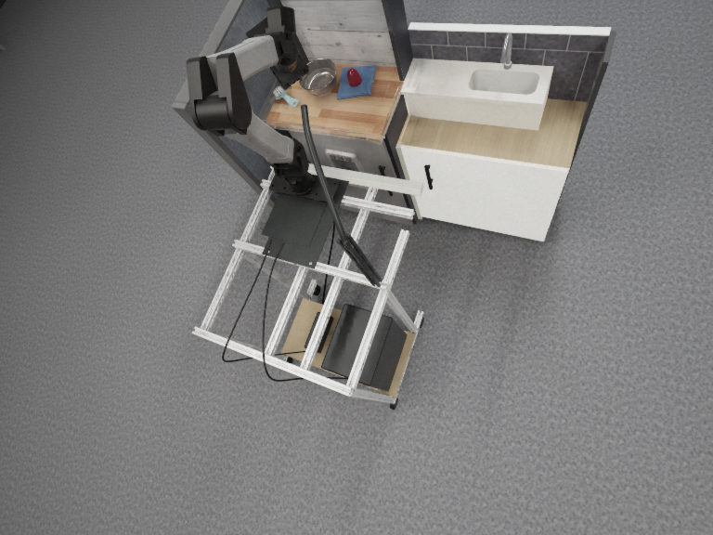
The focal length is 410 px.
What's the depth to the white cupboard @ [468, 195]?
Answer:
1.33 metres
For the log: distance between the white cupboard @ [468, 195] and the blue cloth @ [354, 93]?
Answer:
0.49 metres
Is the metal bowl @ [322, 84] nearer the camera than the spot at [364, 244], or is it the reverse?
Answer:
the metal bowl @ [322, 84]
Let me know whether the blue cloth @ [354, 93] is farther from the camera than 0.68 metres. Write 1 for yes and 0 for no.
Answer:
1
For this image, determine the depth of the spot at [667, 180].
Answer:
1.43 metres
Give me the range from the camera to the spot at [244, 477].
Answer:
1.49 metres
